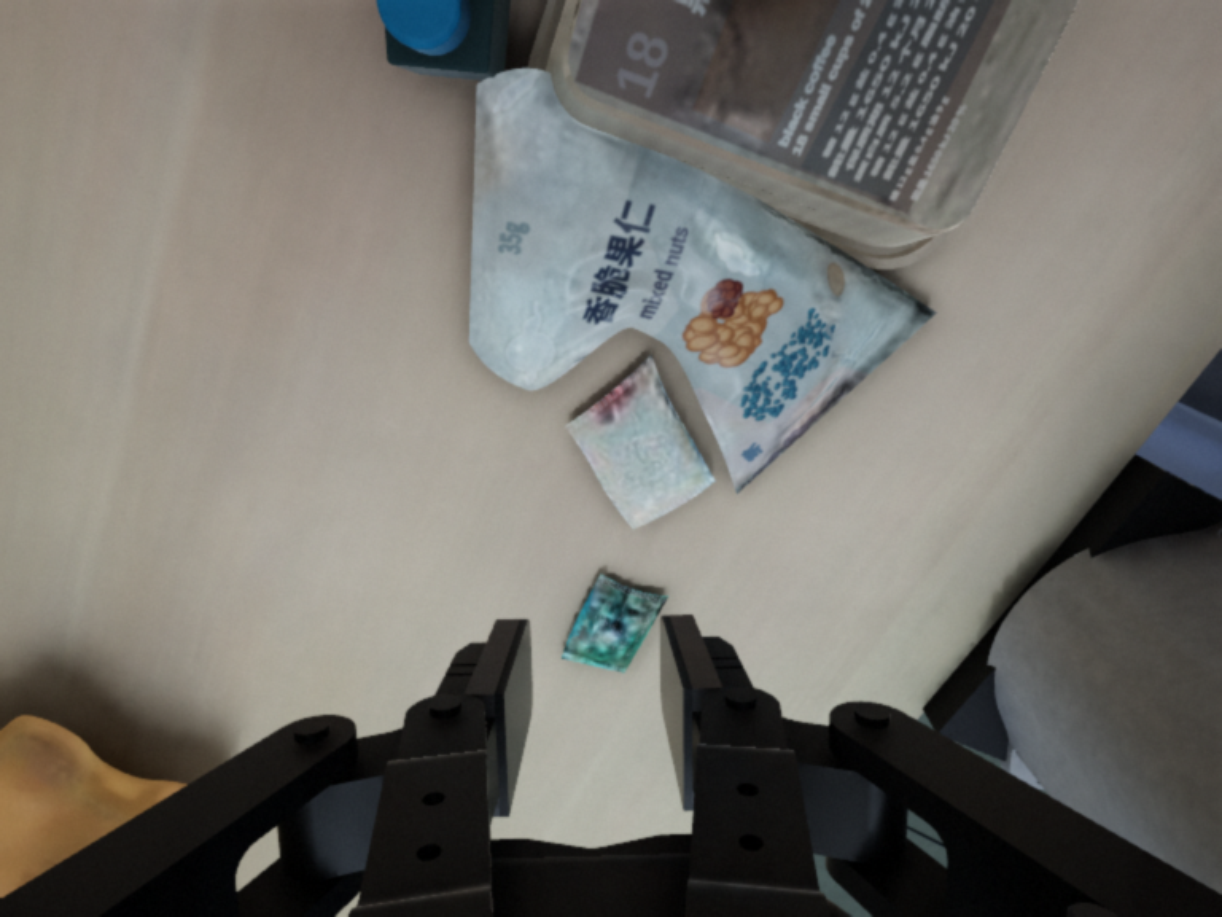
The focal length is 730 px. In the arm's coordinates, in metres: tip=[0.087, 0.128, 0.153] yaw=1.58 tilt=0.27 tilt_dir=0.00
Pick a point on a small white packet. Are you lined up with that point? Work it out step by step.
Small white packet: at (646, 489)
Where the gripper would land: (595, 387)
Gap right in the image ≈ 0.022 m
Gap up in the image ≈ -0.044 m
Image right, in the arm's axes = (cos(yaw), sin(yaw)) = (cos(1.58), sin(1.58)) = (-0.009, 1.000)
Image up, in the arm's axes = (-sin(yaw), cos(yaw)) = (-1.000, -0.009)
Move = gap right * image right + gap up * image up = 0.022 * (-0.009, 1.000) + (-0.044) * (-1.000, -0.009) = (0.044, 0.022) m
New position = tip + move = (0.087, 0.128) + (0.044, 0.022) = (0.131, 0.150) m
Length of the move = sqrt(0.044^2 + 0.022^2) = 0.049 m
Lined up (within 0.02 m)? 0.049 >= 0.02, so no
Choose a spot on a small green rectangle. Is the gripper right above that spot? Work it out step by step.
Small green rectangle: at (611, 624)
Where the gripper would land: (595, 387)
Gap right in the image ≈ 0.005 m
Gap up in the image ≈ -0.120 m
Image right, in the arm's axes = (cos(yaw), sin(yaw)) = (cos(1.58), sin(1.58)) = (-0.009, 1.000)
Image up, in the arm's axes = (-sin(yaw), cos(yaw)) = (-1.000, -0.009)
Move = gap right * image right + gap up * image up = 0.005 * (-0.009, 1.000) + (-0.120) * (-1.000, -0.009) = (0.120, 0.006) m
New position = tip + move = (0.087, 0.128) + (0.120, 0.006) = (0.207, 0.134) m
Length of the move = sqrt(0.120^2 + 0.006^2) = 0.120 m
Lined up (within 0.02 m)? 0.120 >= 0.02, so no
